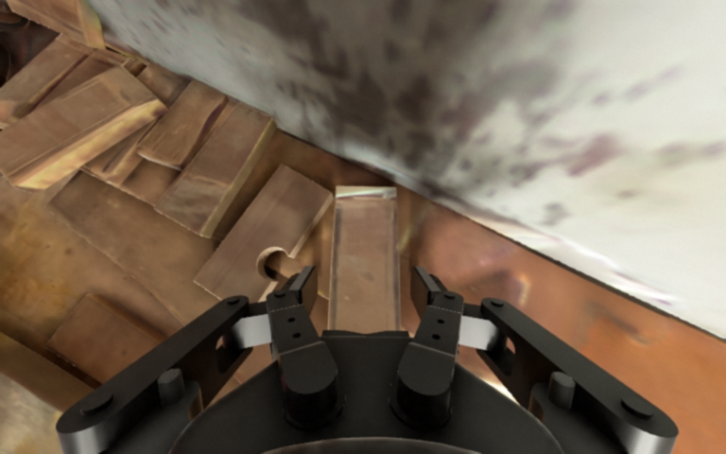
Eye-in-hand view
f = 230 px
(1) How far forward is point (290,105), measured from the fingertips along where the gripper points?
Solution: 0.023 meters
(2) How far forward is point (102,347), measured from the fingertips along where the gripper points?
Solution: 0.007 meters
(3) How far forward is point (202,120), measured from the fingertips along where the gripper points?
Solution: 0.047 meters
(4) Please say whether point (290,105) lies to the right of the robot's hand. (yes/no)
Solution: no
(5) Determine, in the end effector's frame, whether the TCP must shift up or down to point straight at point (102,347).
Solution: down
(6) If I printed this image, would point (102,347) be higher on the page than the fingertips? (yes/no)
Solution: no
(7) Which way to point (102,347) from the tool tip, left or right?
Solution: left
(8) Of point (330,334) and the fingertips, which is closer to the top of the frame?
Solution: the fingertips
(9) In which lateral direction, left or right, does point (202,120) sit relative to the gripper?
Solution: left
